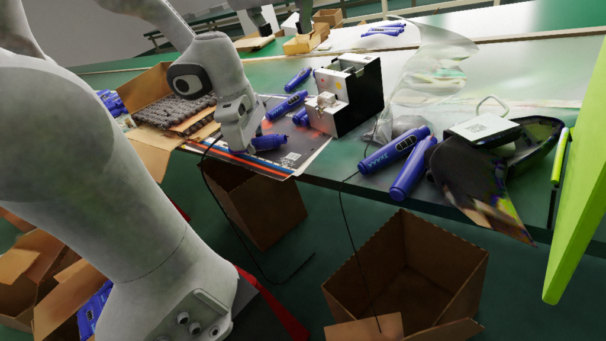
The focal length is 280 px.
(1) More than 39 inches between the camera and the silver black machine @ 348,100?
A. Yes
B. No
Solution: B
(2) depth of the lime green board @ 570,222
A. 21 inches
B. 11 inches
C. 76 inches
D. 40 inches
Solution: B
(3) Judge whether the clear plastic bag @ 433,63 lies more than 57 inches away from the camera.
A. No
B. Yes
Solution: A
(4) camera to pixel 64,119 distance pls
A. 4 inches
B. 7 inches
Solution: B
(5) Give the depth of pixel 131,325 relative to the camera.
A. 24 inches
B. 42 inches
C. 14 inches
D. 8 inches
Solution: C
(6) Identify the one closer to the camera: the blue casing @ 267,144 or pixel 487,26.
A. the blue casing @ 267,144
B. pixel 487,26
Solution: A
